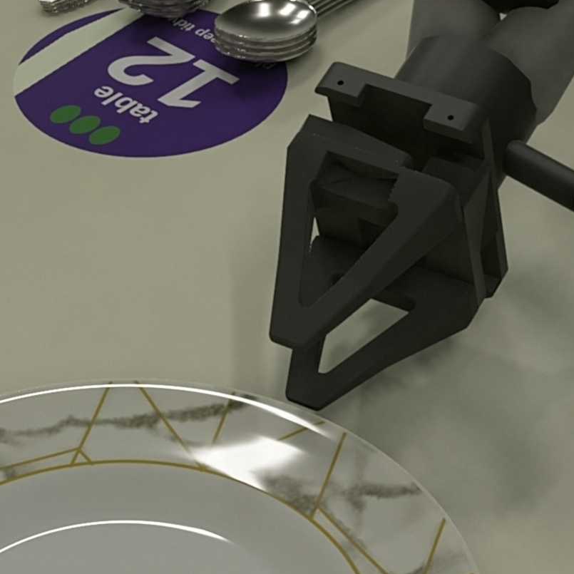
camera to the metal spoon at (262, 26) distance pls
(Unit: millimetres)
Answer:
1090 mm
Compute the depth of point (496, 356) in camera coordinates. (Unit: millimetres)
Answer:
923 mm
Tell me the distance from the viewpoint to point (466, 63). (Unit: millimetres)
Answer:
886 mm
Depth of point (266, 31) minus depth of point (178, 472) (millimetres)?
Answer:
243 mm
Tell me the distance between the camera and point (361, 28). (Unit: millimetres)
Answer:
1113 mm
